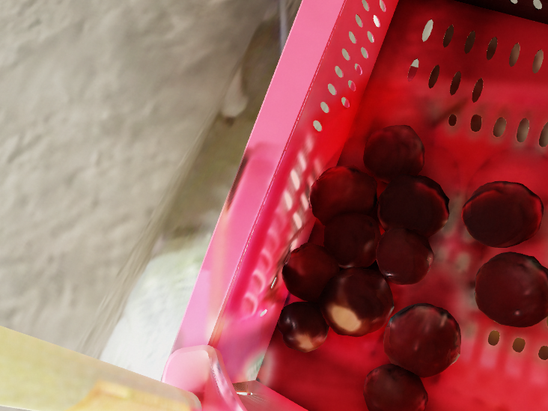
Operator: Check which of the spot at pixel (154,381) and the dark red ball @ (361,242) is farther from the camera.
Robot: the dark red ball @ (361,242)
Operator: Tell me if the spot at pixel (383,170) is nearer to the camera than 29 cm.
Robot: no
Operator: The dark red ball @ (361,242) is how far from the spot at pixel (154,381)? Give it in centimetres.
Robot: 20.4 cm
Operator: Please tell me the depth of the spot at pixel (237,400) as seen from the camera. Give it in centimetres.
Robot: 39.5 cm
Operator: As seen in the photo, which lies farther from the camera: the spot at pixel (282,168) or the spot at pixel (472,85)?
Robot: the spot at pixel (472,85)
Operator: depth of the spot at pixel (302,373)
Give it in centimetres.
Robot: 48.5 cm
